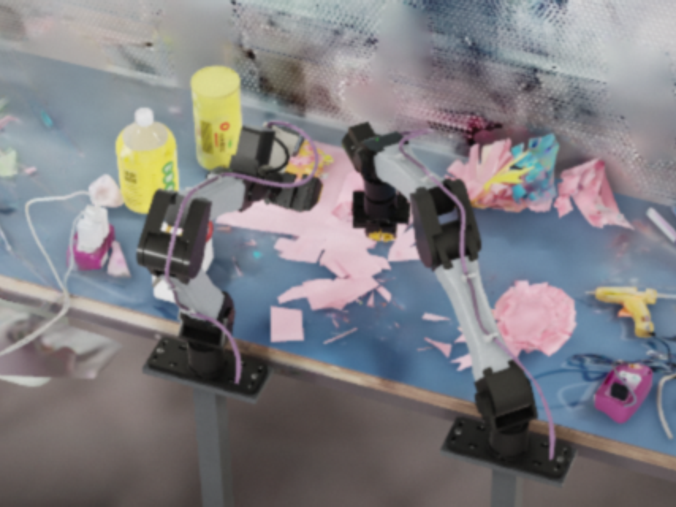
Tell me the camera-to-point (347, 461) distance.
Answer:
Somewhere near 5.14 m.
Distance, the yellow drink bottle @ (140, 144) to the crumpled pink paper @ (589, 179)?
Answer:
Looks like 0.81 m.
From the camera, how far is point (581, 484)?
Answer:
5.08 m.
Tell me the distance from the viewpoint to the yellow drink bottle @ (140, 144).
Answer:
Its depth is about 4.51 m.
